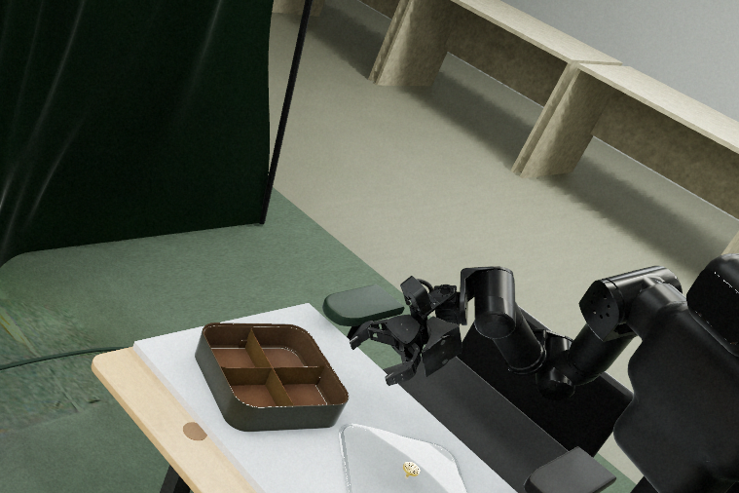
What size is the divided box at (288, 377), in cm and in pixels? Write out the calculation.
Physical span ≈ 27.7 cm
Endpoints: (203, 377), (337, 377)
Span in the image = 337 − 203 = 134 px
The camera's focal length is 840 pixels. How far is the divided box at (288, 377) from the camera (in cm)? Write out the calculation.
Depth = focal length × physical span / span in the image = 840 × 27.7 / 134 = 173.6 cm
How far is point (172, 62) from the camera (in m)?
2.69
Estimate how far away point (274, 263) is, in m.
3.37
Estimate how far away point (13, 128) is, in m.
2.38
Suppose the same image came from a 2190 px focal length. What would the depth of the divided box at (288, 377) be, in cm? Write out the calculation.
Depth = focal length × physical span / span in the image = 2190 × 27.7 / 134 = 452.7 cm
